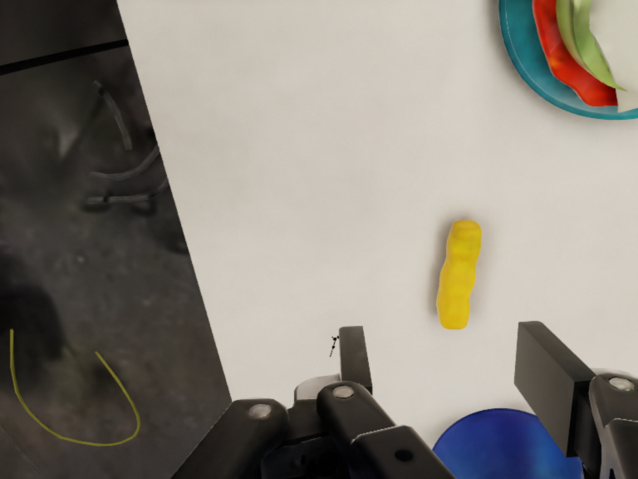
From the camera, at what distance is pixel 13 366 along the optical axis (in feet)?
4.266

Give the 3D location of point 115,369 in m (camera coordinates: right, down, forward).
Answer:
(-0.493, 0.316, 1.306)

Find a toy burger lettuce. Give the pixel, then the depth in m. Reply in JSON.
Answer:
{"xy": [578, 35], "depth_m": 0.161}

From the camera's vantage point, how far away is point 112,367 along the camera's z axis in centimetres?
130.2

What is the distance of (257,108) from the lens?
0.208 metres

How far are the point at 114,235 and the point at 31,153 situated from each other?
0.713ft

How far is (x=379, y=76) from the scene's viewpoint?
0.201 meters

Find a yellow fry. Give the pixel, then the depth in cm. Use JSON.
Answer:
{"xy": [466, 241], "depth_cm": 22.3}

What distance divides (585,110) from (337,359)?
0.161m

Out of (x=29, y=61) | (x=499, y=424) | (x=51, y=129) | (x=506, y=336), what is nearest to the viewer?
(x=506, y=336)

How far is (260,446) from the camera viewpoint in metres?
0.105

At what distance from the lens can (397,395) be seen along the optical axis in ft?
0.947

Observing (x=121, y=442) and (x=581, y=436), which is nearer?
(x=581, y=436)

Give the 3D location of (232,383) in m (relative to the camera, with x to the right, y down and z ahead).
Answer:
(-0.046, 0.077, 0.286)

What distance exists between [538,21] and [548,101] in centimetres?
3.6

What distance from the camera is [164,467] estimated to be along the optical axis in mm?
1499

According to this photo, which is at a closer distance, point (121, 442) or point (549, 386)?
point (549, 386)

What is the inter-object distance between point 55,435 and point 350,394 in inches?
61.47

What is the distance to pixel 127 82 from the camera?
94.4 centimetres
